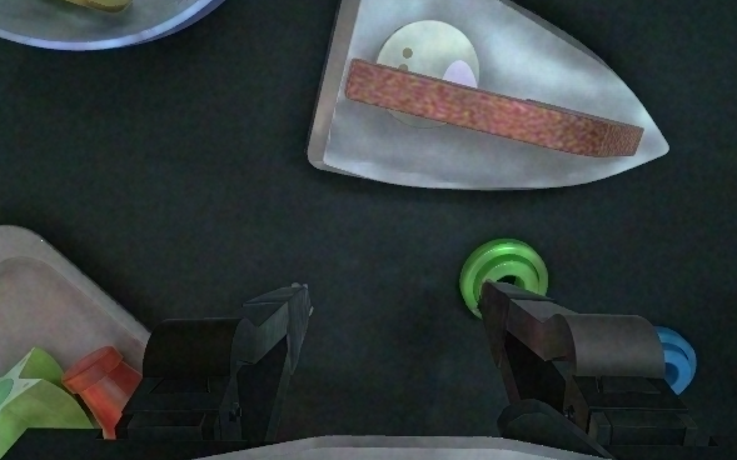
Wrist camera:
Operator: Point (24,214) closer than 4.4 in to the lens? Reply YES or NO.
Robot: NO
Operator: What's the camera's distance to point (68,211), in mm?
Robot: about 242 mm
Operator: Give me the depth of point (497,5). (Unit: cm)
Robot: about 20.2 cm
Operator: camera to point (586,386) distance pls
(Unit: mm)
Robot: about 130 mm
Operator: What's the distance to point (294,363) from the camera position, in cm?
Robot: about 19.3 cm
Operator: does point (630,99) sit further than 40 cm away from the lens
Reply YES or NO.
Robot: NO
